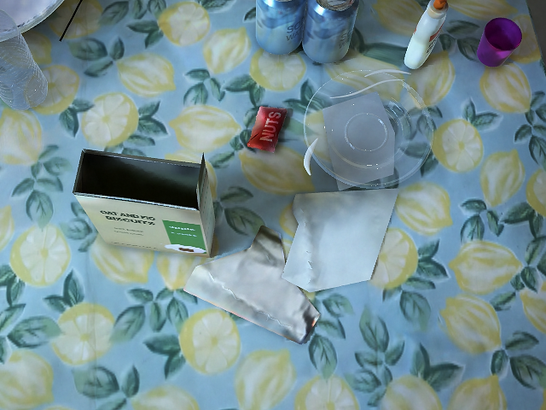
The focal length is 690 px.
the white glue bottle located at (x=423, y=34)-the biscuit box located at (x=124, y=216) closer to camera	the biscuit box
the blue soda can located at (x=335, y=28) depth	874 millimetres
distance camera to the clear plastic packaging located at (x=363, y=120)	930 millimetres
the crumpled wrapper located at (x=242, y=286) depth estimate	848 millimetres
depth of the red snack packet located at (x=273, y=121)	915 millimetres
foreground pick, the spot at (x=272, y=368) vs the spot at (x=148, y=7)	the spot at (x=272, y=368)
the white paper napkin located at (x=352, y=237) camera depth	875 millimetres
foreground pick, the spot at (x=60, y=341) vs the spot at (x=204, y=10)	the spot at (x=60, y=341)
